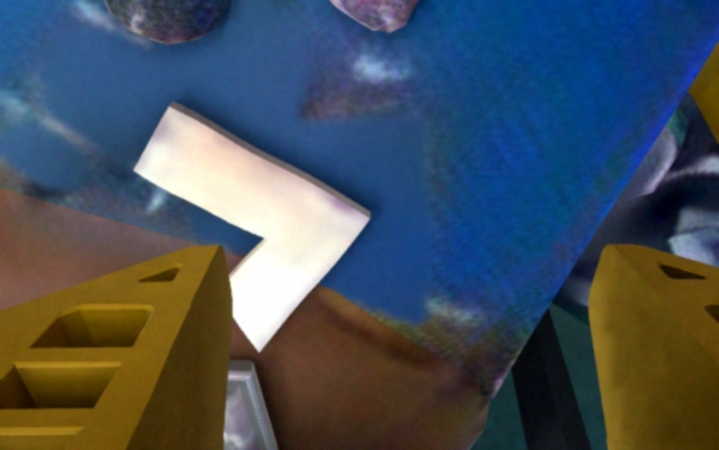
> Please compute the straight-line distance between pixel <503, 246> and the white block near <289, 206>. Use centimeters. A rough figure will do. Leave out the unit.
8
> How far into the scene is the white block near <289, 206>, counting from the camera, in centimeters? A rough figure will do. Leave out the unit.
23
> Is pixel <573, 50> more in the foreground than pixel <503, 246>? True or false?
True
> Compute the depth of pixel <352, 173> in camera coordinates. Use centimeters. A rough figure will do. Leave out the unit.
23
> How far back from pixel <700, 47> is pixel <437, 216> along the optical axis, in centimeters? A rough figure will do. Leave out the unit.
4
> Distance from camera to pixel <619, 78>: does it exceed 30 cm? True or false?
False
